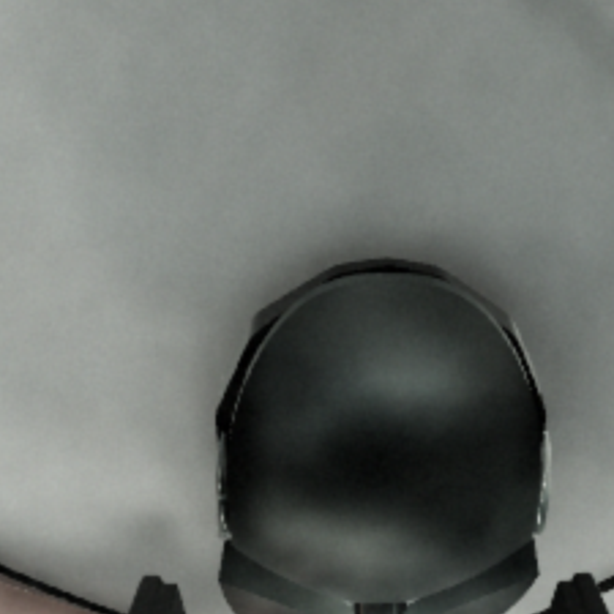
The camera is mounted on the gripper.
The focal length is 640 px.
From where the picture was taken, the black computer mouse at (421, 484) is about 91mm away.
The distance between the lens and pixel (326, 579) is 102mm.
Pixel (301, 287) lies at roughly 99mm from the camera.
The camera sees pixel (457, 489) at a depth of 92mm.
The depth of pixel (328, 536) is 96mm.
